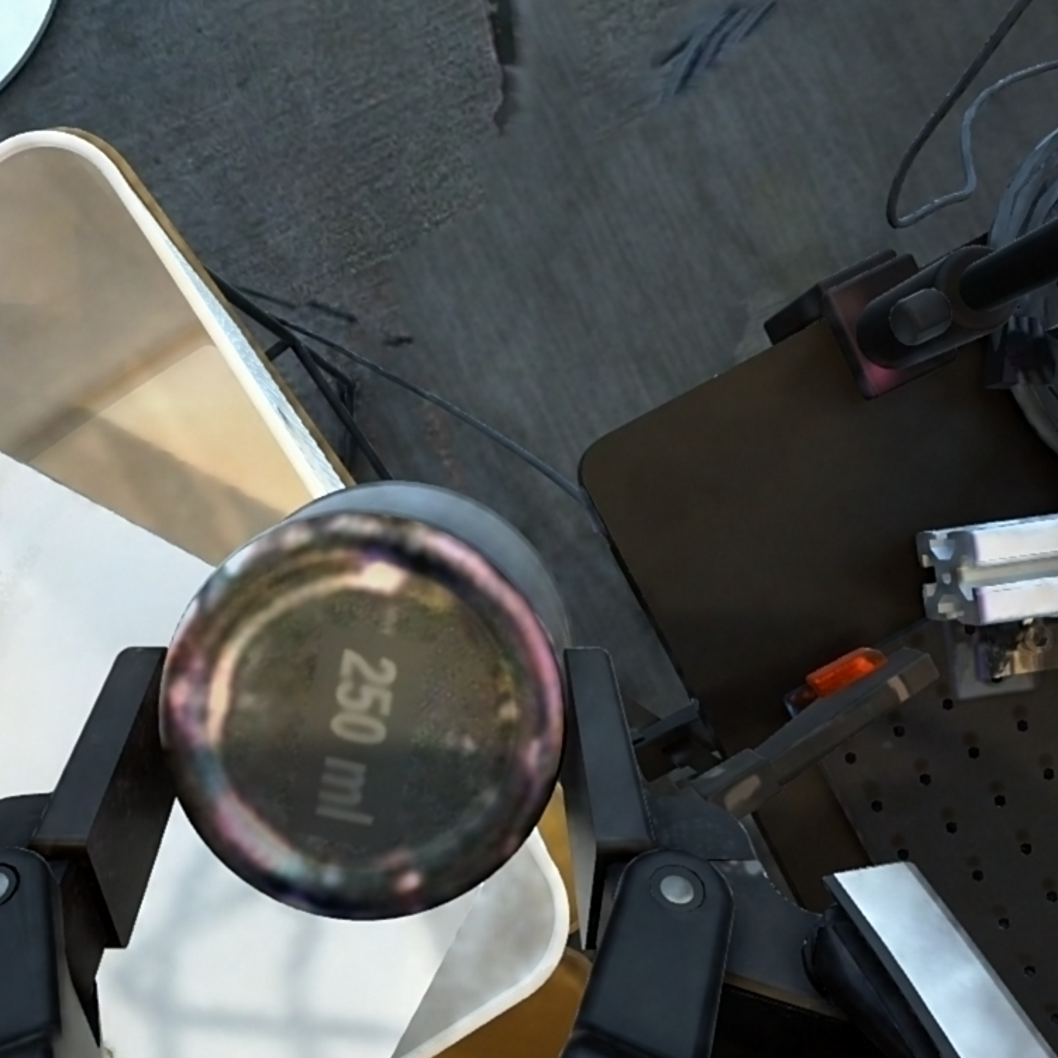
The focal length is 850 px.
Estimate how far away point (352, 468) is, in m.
1.131
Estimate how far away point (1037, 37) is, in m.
1.124
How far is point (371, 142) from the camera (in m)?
1.125
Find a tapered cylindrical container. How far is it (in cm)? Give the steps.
Position in the image: (393, 634)
Opposite edges: (162, 679), (567, 719)
Size in pixels = √((567 − 162)² + (719 − 679)²) = 407 px
Actual size ≈ 5.4 cm
Depth = focal length × actual size / size in pixels = 850 × 5.4 / 407 = 11.3 cm
